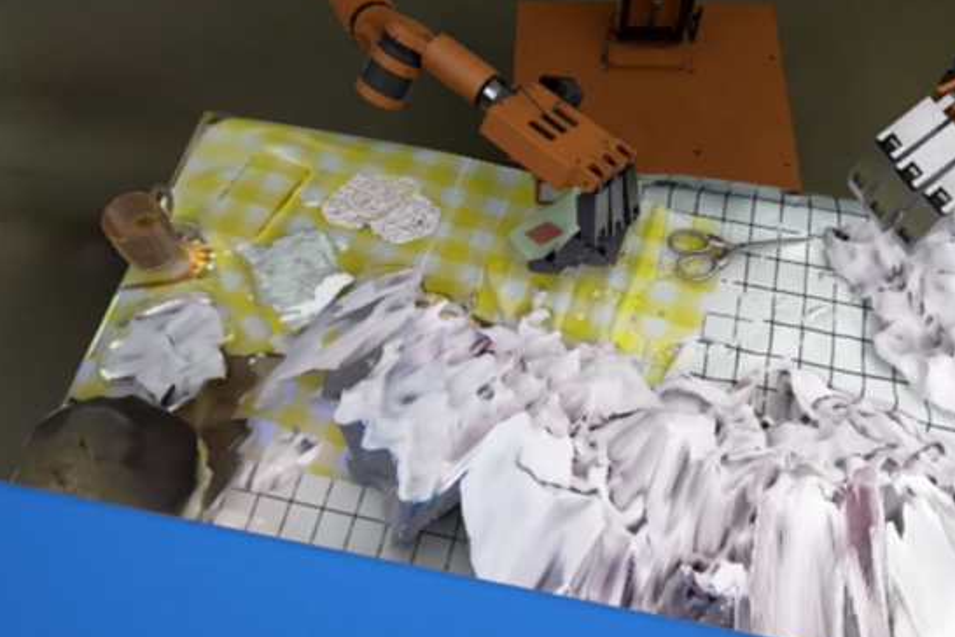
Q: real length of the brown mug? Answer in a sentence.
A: In the real world, the longest dimension of the brown mug is about 0.11 metres.
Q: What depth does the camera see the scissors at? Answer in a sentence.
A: The scissors have a depth from the camera of 1.19 metres.
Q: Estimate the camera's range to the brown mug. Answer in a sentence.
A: The image puts the brown mug at a depth of 1.21 metres.
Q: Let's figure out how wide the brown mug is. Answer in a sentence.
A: From the image, the width of the brown mug is estimated at 0.08 metres.
